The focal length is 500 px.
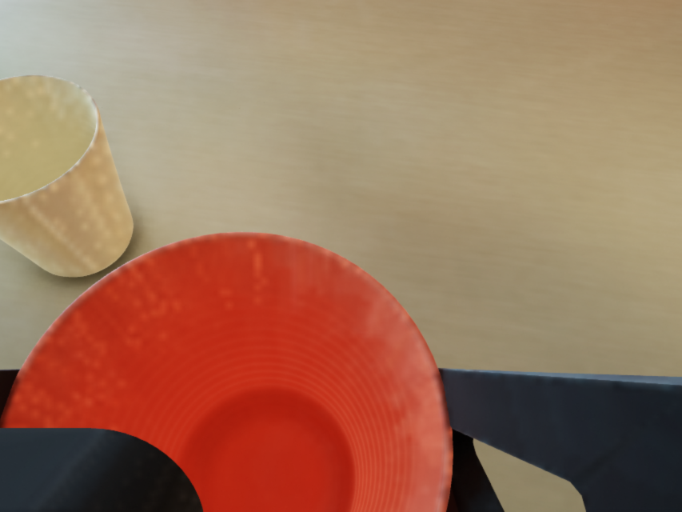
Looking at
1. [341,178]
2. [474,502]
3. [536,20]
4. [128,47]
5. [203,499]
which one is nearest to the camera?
[474,502]

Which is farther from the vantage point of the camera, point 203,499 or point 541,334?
point 541,334

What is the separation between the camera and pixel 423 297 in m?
0.276

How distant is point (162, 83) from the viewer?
358 mm

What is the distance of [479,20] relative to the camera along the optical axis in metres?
0.404

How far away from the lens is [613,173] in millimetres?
326

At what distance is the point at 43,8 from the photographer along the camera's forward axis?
39.9 cm

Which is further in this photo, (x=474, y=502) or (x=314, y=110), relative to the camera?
(x=314, y=110)

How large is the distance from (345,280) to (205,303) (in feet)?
0.121

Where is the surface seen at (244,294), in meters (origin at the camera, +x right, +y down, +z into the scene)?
(-0.023, 0.009, 0.120)

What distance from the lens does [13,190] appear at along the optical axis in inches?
10.34

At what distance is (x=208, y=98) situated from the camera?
1.151 feet

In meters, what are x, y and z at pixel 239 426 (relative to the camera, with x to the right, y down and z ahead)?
(-0.033, 0.056, 0.164)

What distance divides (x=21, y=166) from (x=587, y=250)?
0.317 m

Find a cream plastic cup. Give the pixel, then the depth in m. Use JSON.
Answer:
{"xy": [57, 174], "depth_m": 0.277}

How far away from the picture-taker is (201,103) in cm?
34.8

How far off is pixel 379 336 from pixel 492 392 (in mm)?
41

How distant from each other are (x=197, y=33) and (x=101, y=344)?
0.349m
